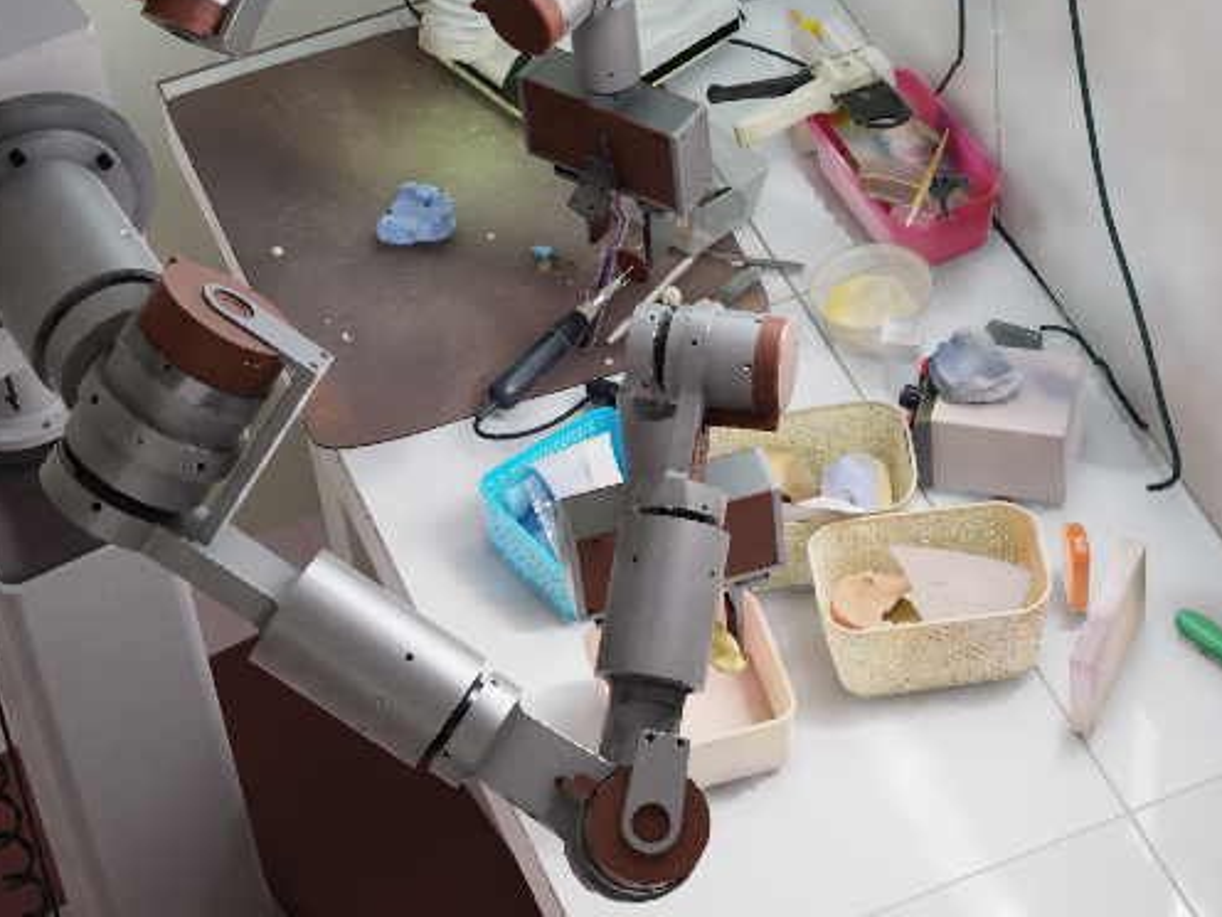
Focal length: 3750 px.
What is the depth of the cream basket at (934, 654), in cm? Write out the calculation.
True size ≈ 18.1 cm
Edge pixels: (820, 613), (1051, 581)
Apparent size = sqrt((1051 - 820)^2 + (613 - 581)^2) = 233 px
Depth = focal length * true size / apparent size = 3750 * 18.1 / 233 = 291.3 cm
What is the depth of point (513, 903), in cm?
327.2
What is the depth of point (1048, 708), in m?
2.782
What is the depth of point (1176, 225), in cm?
276.9
